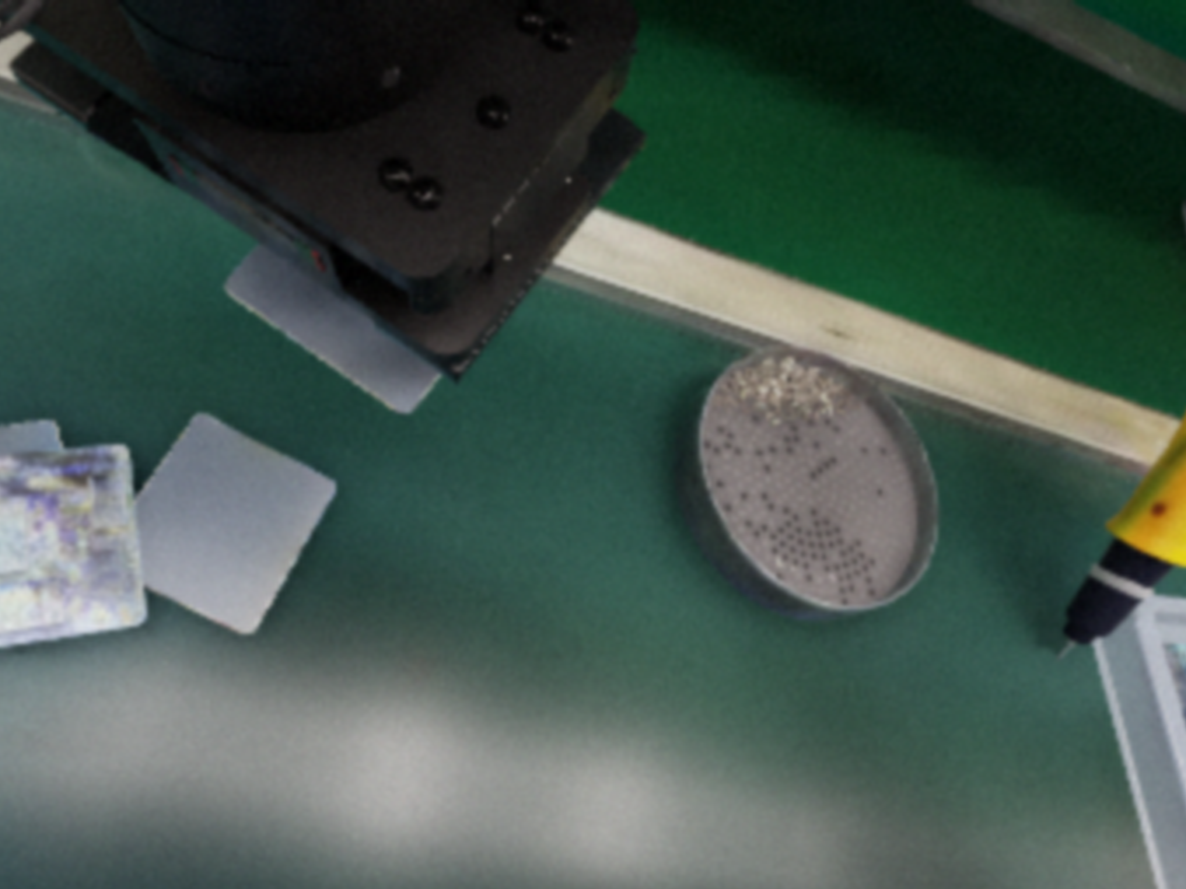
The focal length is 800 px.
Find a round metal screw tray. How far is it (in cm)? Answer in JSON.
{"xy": [851, 488], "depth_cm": 38.6}
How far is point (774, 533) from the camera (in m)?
0.361
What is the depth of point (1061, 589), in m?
0.428
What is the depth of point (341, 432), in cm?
32.2
